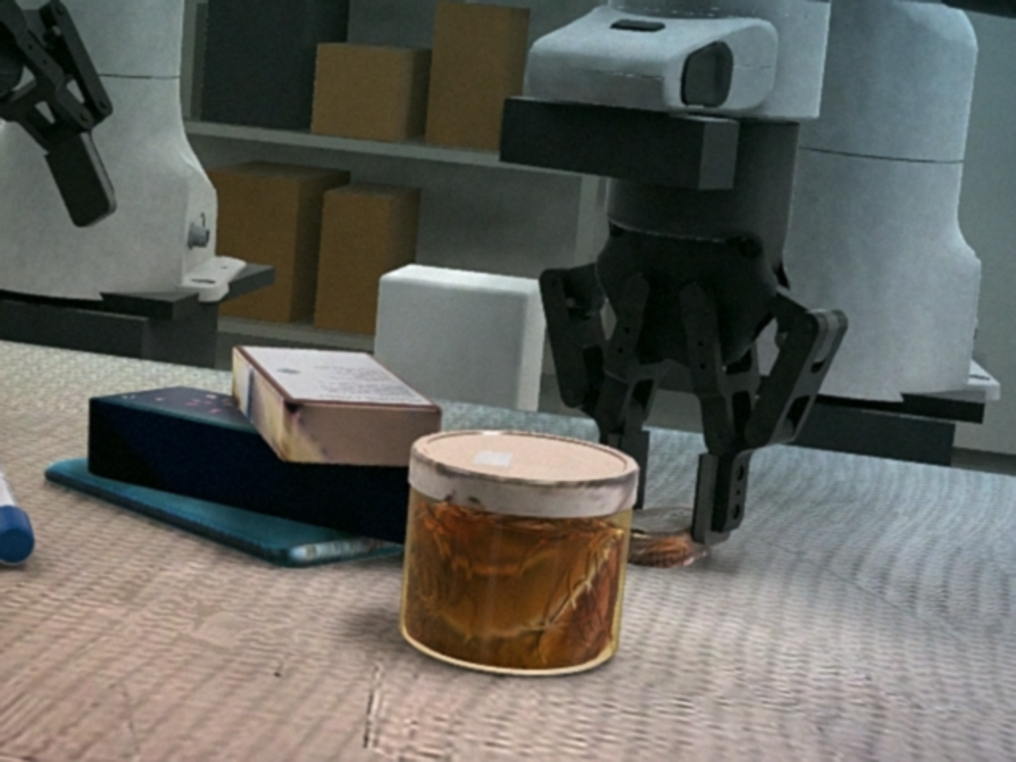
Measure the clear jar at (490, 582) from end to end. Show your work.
True size ≈ 7.6 cm
Endpoints: (403, 574), (623, 595)
Apparent size = √((623 − 403)² + (595 − 574)²) = 221 px
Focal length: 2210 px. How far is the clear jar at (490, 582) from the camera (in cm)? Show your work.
Distance from the camera = focal length × true size ÷ apparent size = 2210 × 7.6 ÷ 221 = 76.0 cm
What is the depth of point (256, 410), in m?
0.884
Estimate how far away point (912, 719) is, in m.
0.731
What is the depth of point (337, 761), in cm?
64.6
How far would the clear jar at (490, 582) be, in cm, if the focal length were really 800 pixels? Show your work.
Distance from the camera = focal length × true size ÷ apparent size = 800 × 7.6 ÷ 221 = 27.5 cm
